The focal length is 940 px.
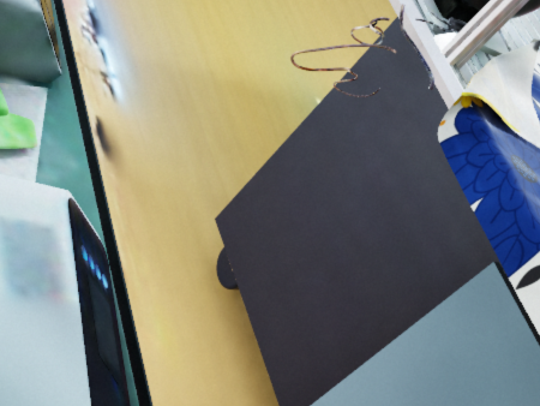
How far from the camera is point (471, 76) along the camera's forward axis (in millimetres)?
1473

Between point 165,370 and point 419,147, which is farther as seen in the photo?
point 165,370

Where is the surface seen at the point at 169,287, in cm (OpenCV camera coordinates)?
(-20.4, 17.2, 189.8)

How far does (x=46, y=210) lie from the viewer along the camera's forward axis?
2.143ft

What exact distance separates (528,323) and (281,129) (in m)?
1.328

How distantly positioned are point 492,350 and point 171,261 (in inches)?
32.17

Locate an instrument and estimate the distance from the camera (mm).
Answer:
[35,378], 559 mm

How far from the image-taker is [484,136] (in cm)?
136.5

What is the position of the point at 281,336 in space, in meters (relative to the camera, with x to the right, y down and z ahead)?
(0.021, 0.249, 1.746)

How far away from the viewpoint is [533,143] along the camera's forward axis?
1440 mm

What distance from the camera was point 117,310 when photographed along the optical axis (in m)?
0.744

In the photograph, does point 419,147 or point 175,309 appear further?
point 175,309

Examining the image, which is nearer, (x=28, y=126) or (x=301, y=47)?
(x=28, y=126)

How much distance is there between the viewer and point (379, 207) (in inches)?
62.89

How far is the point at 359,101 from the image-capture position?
1.669 m

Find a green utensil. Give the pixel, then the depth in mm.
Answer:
(1, 136), 768 mm

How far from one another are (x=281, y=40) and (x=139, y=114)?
2.532 feet

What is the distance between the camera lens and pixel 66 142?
0.832 m

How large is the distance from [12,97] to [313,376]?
3.223 ft
